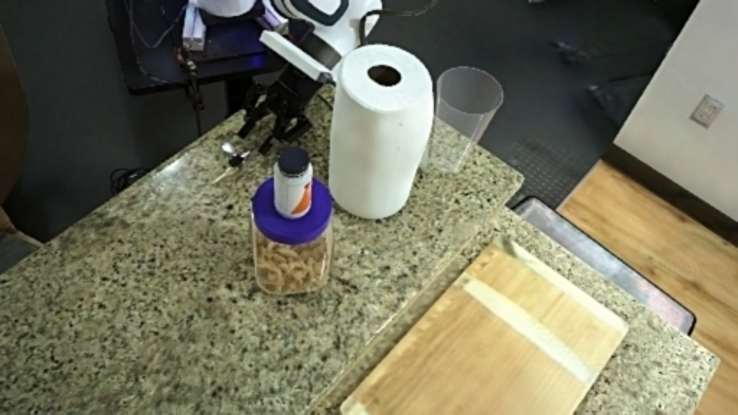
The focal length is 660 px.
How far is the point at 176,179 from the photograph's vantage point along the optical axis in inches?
45.31

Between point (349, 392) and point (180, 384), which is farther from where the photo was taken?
point (349, 392)

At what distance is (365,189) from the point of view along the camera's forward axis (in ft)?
3.52

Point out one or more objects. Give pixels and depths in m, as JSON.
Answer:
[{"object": "white paper towel roll", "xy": [371, 115], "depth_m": 0.927}, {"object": "clear container", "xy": [473, 103], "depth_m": 1.173}, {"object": "keys", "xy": [232, 172], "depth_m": 1.169}]

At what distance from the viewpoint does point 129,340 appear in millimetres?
974

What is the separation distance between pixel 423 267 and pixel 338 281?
147 mm

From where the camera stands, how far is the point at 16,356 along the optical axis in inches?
37.11

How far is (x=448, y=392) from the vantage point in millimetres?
1073

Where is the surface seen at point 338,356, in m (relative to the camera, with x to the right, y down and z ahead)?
(-0.047, 0.226, 0.995)

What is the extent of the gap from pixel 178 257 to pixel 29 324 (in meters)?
0.23

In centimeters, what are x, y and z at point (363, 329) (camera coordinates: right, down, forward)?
(-0.8, 19.0, 102.6)

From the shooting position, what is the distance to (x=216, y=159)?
3.891 ft

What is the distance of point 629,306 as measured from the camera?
1.24 metres

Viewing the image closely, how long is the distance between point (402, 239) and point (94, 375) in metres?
0.52

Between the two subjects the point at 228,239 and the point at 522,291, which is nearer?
the point at 228,239

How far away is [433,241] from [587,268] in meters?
0.35

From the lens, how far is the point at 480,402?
1.07 metres

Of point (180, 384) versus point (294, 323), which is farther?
point (294, 323)
